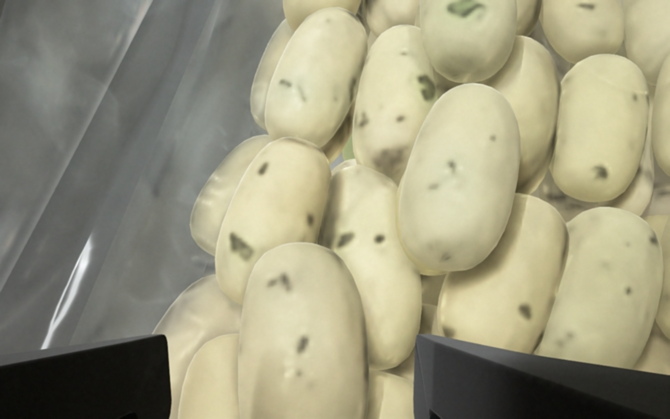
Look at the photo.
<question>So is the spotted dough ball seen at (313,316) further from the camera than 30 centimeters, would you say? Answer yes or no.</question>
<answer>no</answer>
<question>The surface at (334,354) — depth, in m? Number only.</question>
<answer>0.12</answer>
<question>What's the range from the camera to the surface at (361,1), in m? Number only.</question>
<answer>0.22</answer>
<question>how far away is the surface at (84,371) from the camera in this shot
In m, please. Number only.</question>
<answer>0.06</answer>
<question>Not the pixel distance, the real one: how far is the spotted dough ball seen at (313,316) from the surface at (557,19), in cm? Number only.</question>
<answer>16</answer>
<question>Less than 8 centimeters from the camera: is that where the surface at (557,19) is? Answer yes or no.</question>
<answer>no</answer>
